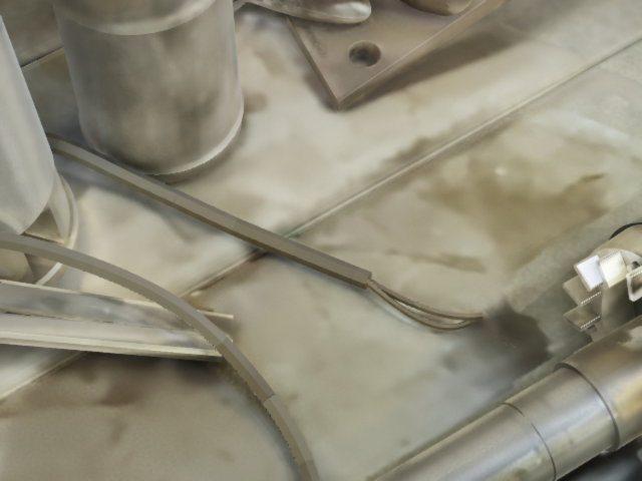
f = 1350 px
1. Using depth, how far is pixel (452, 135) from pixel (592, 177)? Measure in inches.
About 3.2 inches, straight-line.
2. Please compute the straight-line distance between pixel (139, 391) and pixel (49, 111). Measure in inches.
I'd say 7.4 inches.
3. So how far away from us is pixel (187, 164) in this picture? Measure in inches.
The depth is 28.8 inches.
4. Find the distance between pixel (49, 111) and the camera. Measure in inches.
About 30.3 inches from the camera.
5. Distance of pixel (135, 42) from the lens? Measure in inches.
That's 25.3 inches.
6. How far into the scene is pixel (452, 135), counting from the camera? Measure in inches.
Estimated at 29.9 inches.
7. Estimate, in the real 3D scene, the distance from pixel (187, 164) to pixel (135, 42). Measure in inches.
approx 4.1 inches
